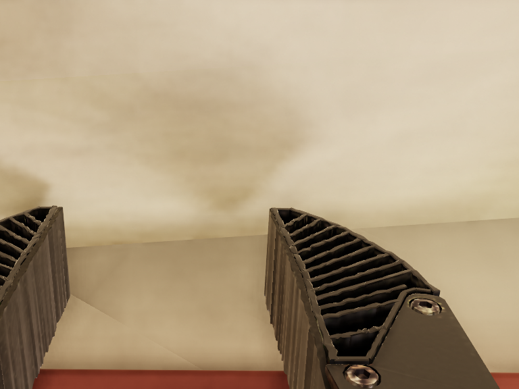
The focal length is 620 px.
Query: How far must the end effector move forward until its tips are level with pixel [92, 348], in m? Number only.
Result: 0.011
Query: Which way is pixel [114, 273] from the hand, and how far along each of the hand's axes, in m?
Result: left 0.018, then down 0.024, then forward 0.028
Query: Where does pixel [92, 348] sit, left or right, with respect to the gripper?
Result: left
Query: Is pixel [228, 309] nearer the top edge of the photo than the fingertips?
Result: no
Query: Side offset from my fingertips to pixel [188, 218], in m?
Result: right 0.005
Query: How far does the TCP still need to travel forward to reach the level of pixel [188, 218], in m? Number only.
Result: 0.025
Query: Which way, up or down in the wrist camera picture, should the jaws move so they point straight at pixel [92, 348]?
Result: down
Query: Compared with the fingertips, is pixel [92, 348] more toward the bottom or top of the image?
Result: bottom
